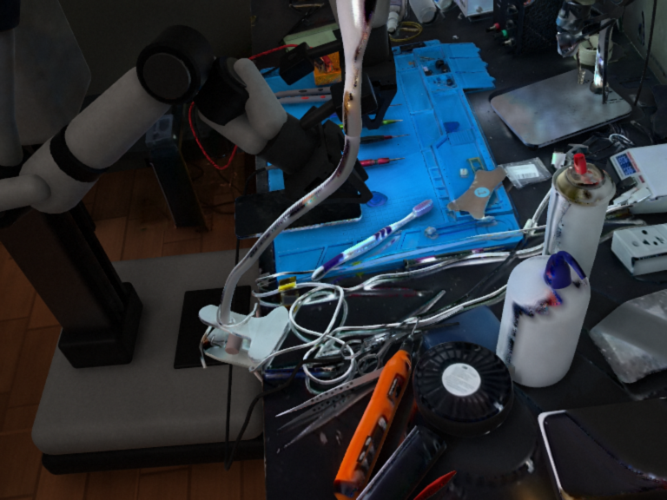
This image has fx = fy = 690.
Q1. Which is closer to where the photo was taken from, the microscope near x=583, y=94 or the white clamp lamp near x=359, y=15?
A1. The white clamp lamp

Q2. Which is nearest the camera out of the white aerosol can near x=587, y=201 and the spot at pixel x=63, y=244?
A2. The white aerosol can near x=587, y=201

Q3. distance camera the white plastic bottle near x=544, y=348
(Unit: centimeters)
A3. 63.7 centimetres

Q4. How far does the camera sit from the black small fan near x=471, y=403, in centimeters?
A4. 64.7 centimetres

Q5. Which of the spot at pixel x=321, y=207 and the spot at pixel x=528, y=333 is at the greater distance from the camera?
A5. The spot at pixel x=321, y=207

